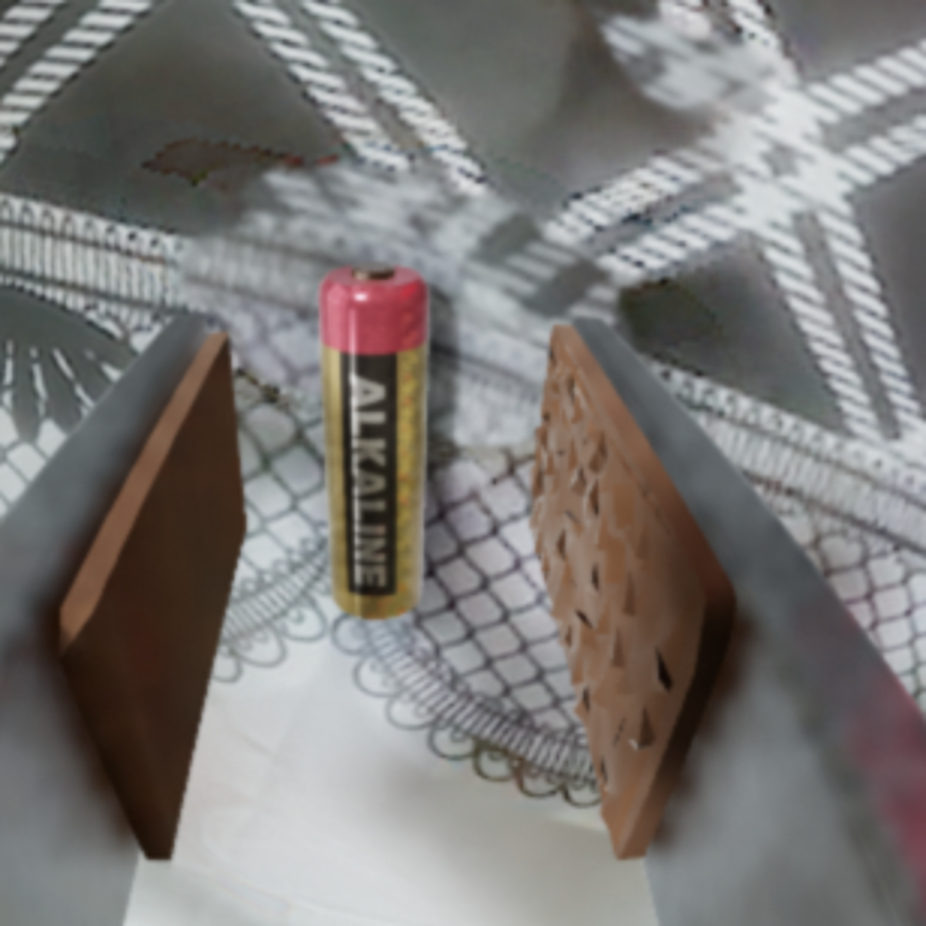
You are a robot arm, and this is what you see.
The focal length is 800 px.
The gold battery seen at (x=374, y=545) lies at roughly one hundred nine millimetres from the camera.
The true width of the gold battery seen at (x=374, y=545) is thirteen millimetres.
